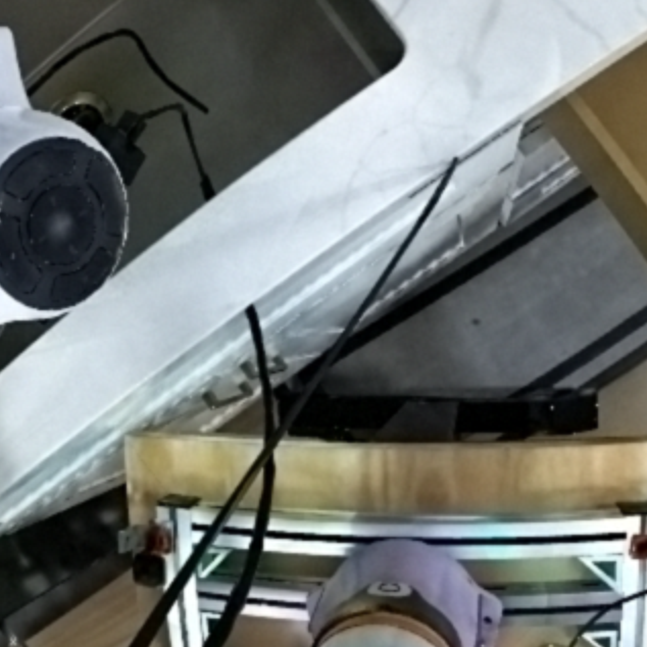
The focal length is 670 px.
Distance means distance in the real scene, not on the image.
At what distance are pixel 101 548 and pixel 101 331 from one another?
2.361 feet

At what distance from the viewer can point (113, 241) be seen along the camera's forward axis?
10.77 inches

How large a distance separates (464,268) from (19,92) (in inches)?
43.40

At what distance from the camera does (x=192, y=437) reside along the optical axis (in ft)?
2.378

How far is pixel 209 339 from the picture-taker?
517 mm

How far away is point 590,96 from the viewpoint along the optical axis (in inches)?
24.57

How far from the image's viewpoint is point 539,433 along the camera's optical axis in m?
1.237

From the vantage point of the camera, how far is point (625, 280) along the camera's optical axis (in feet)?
4.174

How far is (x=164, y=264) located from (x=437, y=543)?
35.7cm

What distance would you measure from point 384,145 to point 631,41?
0.206m

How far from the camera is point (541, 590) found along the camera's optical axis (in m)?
0.601

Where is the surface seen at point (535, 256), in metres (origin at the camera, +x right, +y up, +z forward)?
(0.432, 0.135, 1.313)

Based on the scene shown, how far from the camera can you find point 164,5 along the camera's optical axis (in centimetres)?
76.8

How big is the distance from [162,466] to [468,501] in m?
0.327

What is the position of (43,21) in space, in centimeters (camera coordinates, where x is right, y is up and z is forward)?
(-36.5, 35.8, 73.3)

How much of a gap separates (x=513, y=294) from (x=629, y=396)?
0.329 m

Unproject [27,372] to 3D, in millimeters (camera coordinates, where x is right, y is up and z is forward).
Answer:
(-253, -46, 537)

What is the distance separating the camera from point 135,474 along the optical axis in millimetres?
723
